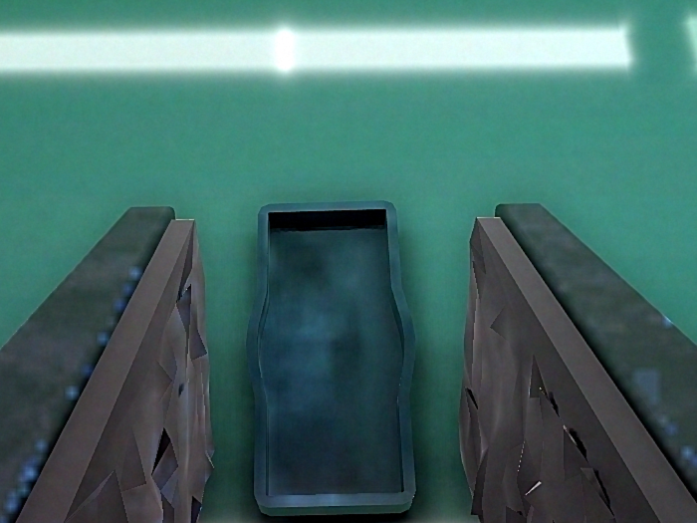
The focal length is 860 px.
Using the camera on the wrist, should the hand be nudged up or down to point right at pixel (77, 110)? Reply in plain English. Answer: To point straight at pixel (77, 110), the robot's hand shifts in its camera picture up.
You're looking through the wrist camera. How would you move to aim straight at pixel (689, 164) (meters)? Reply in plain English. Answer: To face pixel (689, 164) head-on, the hand should translate 0.04 m right and 0.01 m up.
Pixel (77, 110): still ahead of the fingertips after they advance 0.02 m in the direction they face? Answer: yes
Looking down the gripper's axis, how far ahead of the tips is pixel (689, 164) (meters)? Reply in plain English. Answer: The forward offset of pixel (689, 164) from the gripper's fingertips along the tool axis is 0.03 m.
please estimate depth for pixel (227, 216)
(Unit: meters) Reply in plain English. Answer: The camera sees pixel (227, 216) at a depth of 0.10 m.
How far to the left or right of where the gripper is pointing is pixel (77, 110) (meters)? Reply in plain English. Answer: Compared with the fingertips, pixel (77, 110) sits off to the side by 0.03 m left.
